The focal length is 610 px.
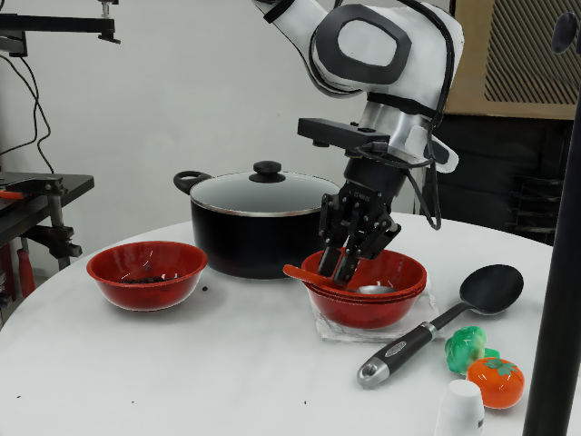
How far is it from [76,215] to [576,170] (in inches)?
87.87

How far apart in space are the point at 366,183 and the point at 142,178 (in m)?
1.643

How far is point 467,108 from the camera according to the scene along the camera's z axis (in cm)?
118.6

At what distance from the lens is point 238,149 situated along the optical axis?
212.3 cm

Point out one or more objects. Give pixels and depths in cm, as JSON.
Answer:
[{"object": "red tomato", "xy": [497, 377], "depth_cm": 60.7}, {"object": "red bowl", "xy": [141, 255], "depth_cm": 90.7}, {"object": "black serving spoon", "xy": [502, 287], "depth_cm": 86.1}, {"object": "cookware", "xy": [262, 195], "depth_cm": 91.3}]

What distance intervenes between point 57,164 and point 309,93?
3.326 ft

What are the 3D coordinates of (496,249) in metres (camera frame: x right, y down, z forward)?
(0.359, 0.055, 1.061)

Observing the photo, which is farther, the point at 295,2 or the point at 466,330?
the point at 295,2

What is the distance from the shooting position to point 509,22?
1122mm

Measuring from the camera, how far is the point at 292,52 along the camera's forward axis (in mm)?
1980

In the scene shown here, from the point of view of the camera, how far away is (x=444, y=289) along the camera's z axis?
900 millimetres

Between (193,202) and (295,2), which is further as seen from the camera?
(193,202)

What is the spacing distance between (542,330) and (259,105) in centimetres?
174.3

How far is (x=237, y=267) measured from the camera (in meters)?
0.910

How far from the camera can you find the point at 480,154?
128.7 cm

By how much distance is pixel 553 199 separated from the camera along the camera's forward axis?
4.136 feet

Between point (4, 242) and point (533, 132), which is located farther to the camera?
point (533, 132)

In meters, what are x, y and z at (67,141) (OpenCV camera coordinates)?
(-0.832, -0.286, 2.266)
